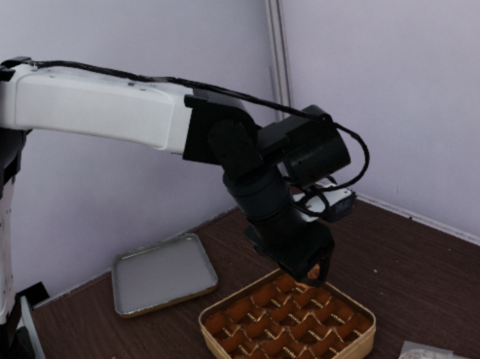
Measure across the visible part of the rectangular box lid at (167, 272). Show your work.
Real span ≈ 19.3 cm
Opposite edges: (112, 289), (209, 260)
Span in pixels = √((209 − 112)² + (289 − 260)²) = 101 px
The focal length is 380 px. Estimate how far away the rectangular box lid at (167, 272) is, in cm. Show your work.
Depth = focal length × real span / span in pixels = 380 × 19.3 / 101 = 72.6 cm
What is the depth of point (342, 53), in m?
0.77
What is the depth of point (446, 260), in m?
0.61
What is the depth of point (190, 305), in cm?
61.1
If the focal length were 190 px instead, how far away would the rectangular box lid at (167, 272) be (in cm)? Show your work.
Depth = focal length × real span / span in pixels = 190 × 19.3 / 101 = 36.3 cm
